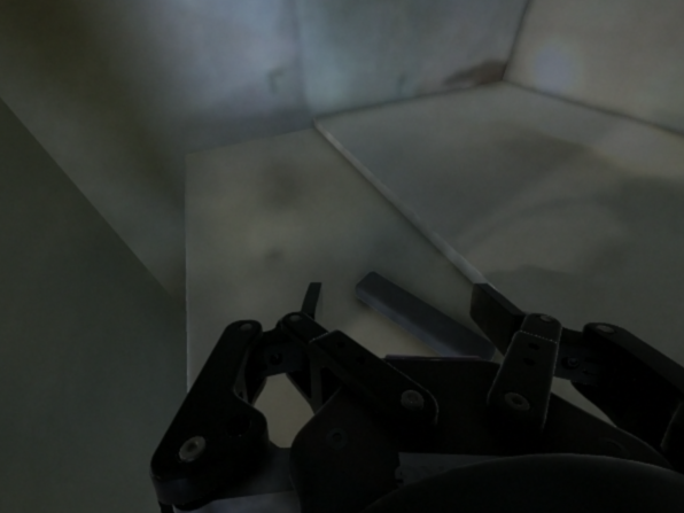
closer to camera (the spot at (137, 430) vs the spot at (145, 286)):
the spot at (137, 430)
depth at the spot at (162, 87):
12.8 in
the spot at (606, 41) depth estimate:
14.7 in
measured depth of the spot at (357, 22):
14.2 in
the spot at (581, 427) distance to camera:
2.6 in
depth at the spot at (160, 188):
15.9 in
